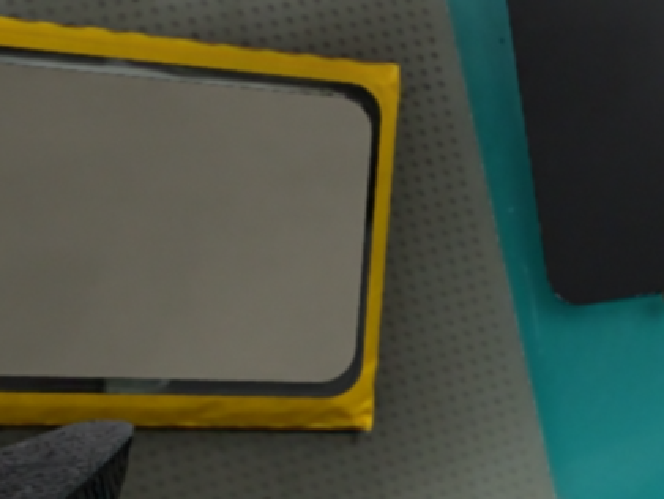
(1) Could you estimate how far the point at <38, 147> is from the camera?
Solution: Roughly 8.9 in.
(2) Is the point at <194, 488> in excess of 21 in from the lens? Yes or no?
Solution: No.
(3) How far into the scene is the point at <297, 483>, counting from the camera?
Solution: Roughly 9.7 in.
